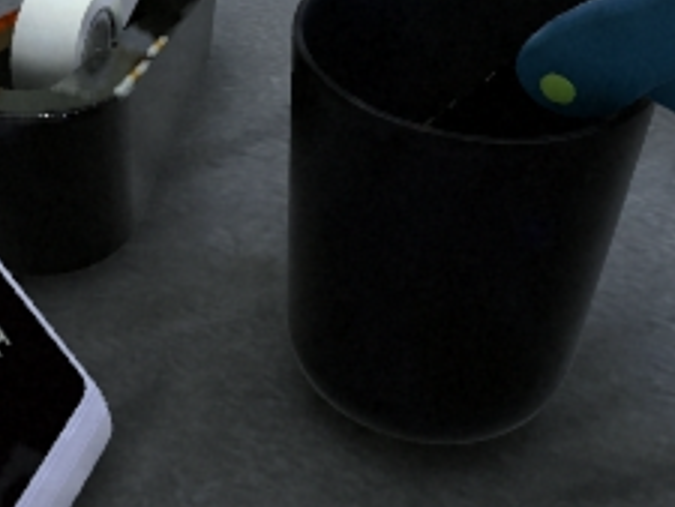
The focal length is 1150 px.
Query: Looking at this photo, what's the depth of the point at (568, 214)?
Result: 24.6 centimetres
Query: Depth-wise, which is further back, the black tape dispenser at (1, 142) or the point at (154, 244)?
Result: the point at (154, 244)
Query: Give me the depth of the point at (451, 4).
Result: 29.6 centimetres
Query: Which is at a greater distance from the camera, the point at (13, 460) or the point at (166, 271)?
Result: the point at (166, 271)
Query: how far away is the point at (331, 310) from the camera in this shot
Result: 27.8 centimetres
